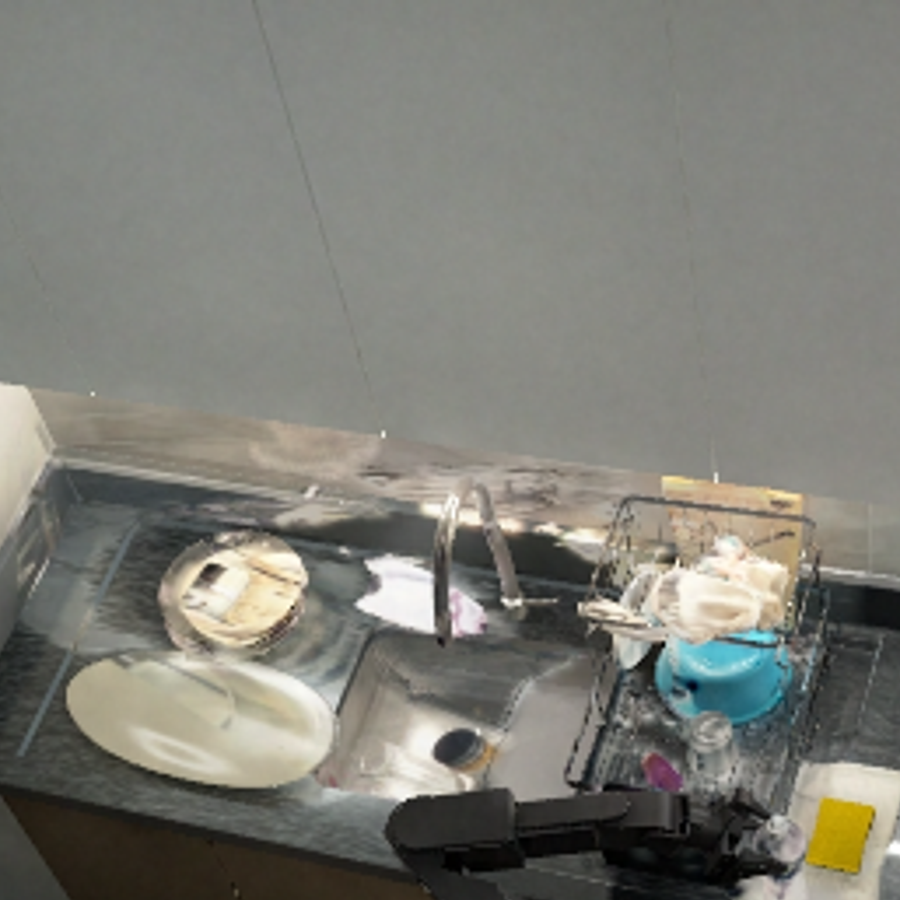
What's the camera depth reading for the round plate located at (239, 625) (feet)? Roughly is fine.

11 ft

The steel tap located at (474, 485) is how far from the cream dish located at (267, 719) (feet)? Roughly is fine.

2 ft

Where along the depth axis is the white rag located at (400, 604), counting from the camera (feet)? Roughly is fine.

11 ft

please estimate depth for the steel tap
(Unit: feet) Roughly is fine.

9 ft

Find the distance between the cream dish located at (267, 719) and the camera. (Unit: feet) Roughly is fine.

10 ft

